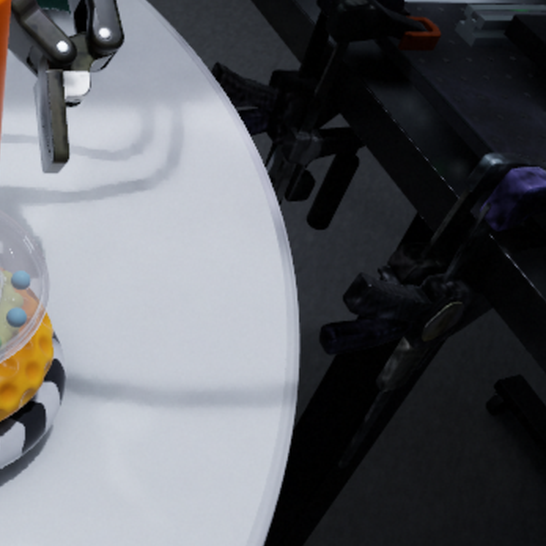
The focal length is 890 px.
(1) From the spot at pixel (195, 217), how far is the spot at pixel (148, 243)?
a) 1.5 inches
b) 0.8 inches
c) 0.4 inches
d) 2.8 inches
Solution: a
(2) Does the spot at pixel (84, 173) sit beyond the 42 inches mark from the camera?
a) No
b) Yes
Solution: a
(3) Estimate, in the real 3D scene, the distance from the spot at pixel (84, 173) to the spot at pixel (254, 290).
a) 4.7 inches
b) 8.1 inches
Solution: a
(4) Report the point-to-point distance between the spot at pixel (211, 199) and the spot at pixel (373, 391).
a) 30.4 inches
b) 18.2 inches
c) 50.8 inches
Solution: b
